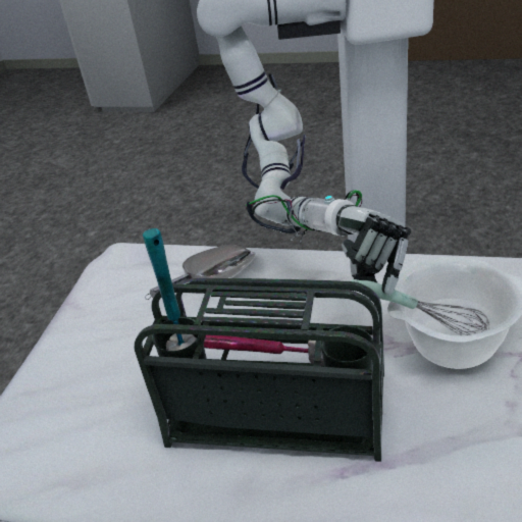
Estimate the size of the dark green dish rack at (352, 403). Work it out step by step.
Actual span ≈ 34.8 cm
Edge pixels: (137, 361), (384, 372)
Span in the image = sqrt((384 - 137)^2 + (372 - 361)^2) = 247 px
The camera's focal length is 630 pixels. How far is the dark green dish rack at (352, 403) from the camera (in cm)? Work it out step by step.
Depth = focal length * actual span / span in the image = 630 * 34.8 / 247 = 88.8 cm
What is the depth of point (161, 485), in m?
0.961
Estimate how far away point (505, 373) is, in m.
1.052
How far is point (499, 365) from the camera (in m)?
1.068
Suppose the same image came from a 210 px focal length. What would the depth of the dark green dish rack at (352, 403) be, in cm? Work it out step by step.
Depth = focal length * actual span / span in the image = 210 * 34.8 / 247 = 29.6 cm
